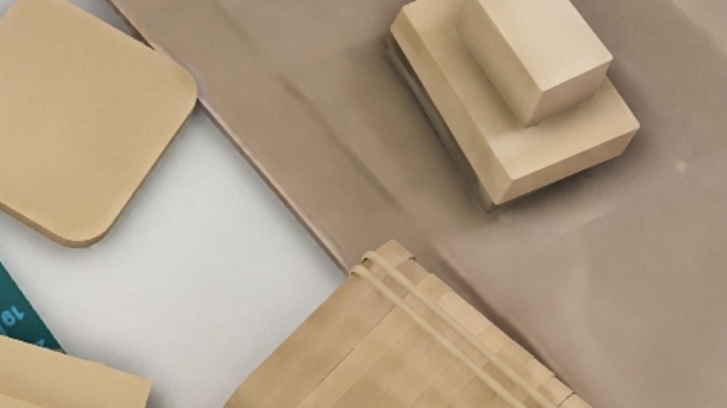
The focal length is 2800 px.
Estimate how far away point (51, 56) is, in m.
0.659
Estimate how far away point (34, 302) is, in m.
0.632
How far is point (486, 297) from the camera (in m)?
0.646
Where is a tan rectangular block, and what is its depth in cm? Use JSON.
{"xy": [538, 82], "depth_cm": 63.3}
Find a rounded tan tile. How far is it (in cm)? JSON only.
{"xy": [31, 135], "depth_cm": 64.8}
